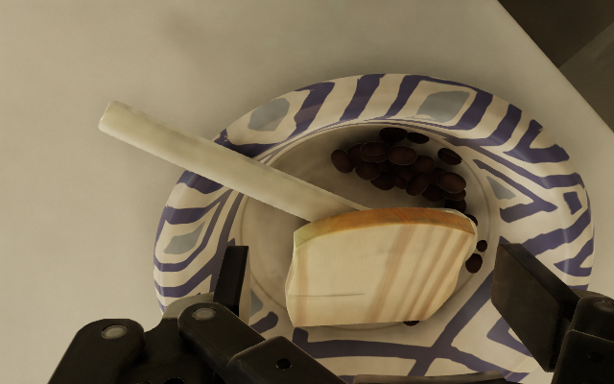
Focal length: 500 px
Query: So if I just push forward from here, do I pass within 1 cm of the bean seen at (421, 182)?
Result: no
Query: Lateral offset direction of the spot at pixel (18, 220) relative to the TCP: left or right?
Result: left
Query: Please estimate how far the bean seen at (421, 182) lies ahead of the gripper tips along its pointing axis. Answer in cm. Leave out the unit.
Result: 1.7
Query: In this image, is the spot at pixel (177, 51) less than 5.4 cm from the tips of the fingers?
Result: no
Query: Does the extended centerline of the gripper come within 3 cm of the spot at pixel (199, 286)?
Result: no
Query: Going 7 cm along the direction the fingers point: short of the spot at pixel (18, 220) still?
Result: no
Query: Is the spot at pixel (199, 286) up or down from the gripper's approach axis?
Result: down
